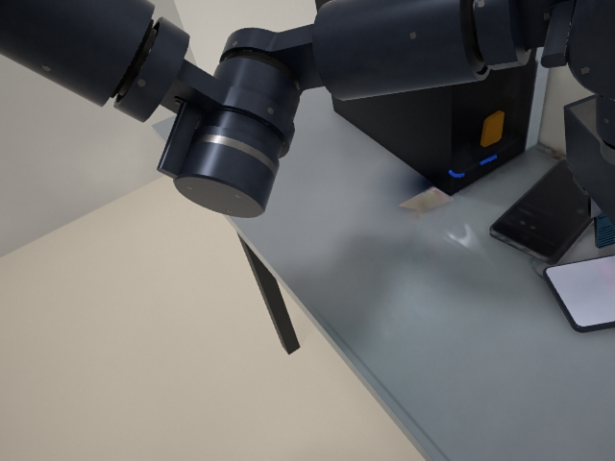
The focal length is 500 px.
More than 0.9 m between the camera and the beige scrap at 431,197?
no
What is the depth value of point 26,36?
around 0.30 m
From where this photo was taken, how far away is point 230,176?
around 0.35 m
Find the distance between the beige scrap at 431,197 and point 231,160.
around 0.37 m
